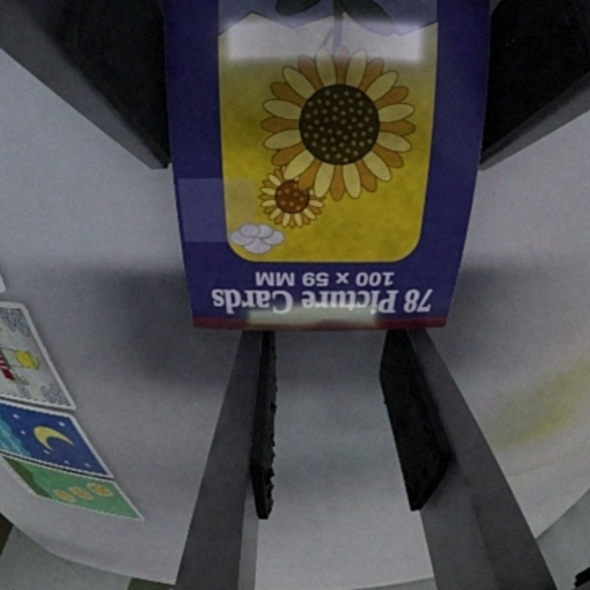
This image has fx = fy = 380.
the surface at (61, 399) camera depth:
14.4 centimeters
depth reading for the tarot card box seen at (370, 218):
7.0 centimeters
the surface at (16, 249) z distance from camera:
10.4 centimeters
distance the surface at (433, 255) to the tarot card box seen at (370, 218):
1.6 centimeters
